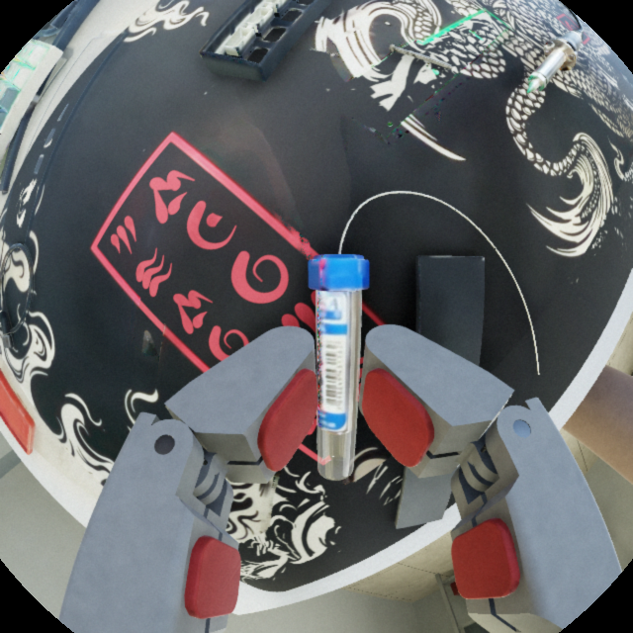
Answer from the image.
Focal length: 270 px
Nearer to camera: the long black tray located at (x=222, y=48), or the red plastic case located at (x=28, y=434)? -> the long black tray
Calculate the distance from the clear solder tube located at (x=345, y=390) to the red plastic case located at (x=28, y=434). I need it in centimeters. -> 28.0 centimeters
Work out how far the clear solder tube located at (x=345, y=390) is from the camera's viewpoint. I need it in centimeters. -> 10.2 centimeters
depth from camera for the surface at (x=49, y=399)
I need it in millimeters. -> 126 millimeters
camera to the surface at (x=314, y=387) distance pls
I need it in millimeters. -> 89 millimeters
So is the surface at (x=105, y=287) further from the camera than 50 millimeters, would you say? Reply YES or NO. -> YES
